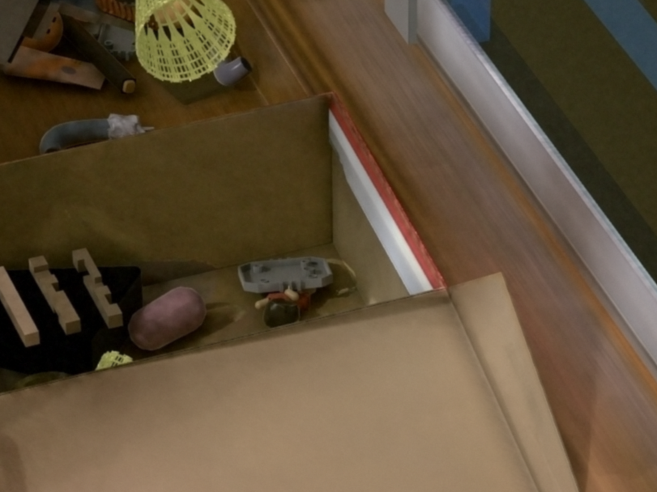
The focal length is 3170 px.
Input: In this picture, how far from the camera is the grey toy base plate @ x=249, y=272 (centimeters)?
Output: Approximately 201 cm.
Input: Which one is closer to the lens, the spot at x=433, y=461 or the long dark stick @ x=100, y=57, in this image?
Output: The spot at x=433, y=461.
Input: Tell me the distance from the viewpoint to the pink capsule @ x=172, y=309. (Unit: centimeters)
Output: Approximately 194 cm.
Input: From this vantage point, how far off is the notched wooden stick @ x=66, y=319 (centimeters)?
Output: Approximately 190 cm.
